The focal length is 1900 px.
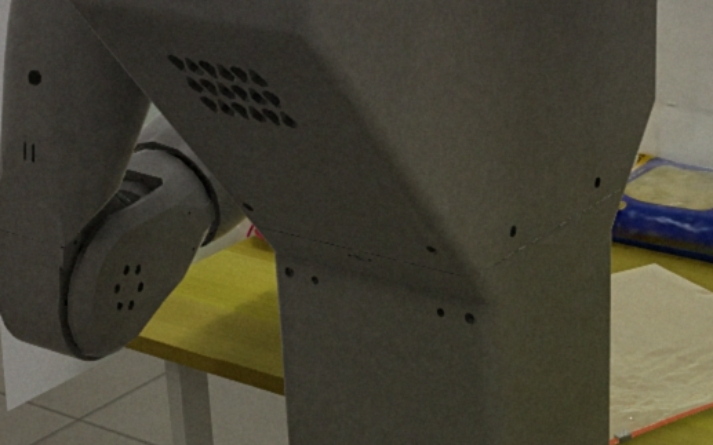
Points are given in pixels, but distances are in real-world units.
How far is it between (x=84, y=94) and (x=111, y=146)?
4.2cm

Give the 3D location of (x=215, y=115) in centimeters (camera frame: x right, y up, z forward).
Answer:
(-8.5, 6.5, 115.0)

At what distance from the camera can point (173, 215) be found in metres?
1.388

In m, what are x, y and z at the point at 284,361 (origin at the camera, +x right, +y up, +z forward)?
(-0.051, -0.099, 1.339)

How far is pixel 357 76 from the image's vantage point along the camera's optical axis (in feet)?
3.433

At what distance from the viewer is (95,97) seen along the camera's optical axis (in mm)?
1279

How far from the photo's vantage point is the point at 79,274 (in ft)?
4.307

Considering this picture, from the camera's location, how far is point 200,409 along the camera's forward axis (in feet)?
6.006

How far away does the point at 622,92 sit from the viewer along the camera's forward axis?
4.229 ft

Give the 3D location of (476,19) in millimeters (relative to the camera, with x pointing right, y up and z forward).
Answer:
(71, 120, 1130)

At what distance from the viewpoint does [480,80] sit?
1.146 meters

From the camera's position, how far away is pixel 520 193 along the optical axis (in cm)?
120.7

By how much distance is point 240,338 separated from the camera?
5.685 feet

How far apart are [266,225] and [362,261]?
0.239 ft
